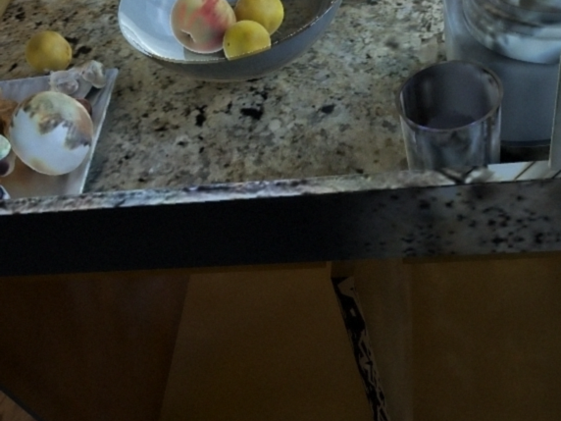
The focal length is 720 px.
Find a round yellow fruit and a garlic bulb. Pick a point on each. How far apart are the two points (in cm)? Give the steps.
Round yellow fruit: pixel (42, 47), depth ≈ 96.5 cm
Garlic bulb: pixel (78, 78), depth ≈ 91.1 cm
Gap in the image plane ≈ 8.4 cm
Depth gap = 96.5 - 91.1 = 5.4 cm
Distance = √(gap in the image plane² + depth gap²) = √(8.4² + 5.4²) = 10.0 cm
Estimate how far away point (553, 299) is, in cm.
152.9
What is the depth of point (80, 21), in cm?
108.2
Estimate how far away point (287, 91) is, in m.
0.889
